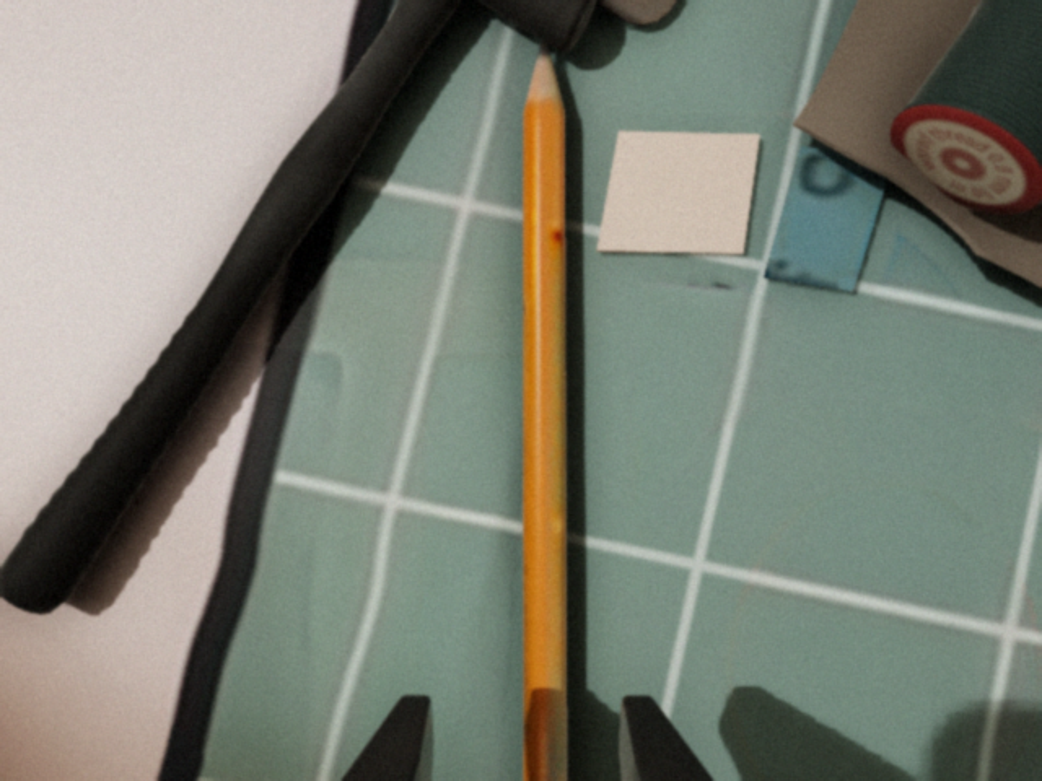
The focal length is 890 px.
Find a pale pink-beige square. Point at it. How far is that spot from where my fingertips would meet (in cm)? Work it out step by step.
Where the fingertips would meet: pixel (526, 722), depth ≈ 12.7 cm
Pale pink-beige square: pixel (666, 210), depth ≈ 16.3 cm
Forward = object depth - fingertip depth = 16.3 - 12.7 = 3.6 cm
Right of the fingertips ≈ 2.6 cm
Down from the fingertips ≈ -8.0 cm
Straight-line distance = √(forward² + right² + down²) = √(3.6² + 2.6² + (-8.0)²) = 9.1 cm
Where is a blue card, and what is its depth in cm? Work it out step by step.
Pixel: (814, 218)
Edges: (783, 209), (870, 234)
Size in pixels = √((870 - 783)² + (234 - 209)²) = 91 px
Actual size ≈ 1.7 cm
Depth = focal length × actual size / size in pixels = 890 × 1.7 / 91 = 16.6 cm
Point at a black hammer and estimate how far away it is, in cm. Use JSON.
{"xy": [238, 282], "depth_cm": 15.3}
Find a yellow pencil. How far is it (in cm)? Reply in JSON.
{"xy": [546, 145], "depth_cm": 15.7}
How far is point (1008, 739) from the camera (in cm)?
16.0
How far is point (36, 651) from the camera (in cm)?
15.9
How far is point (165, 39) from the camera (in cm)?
16.6
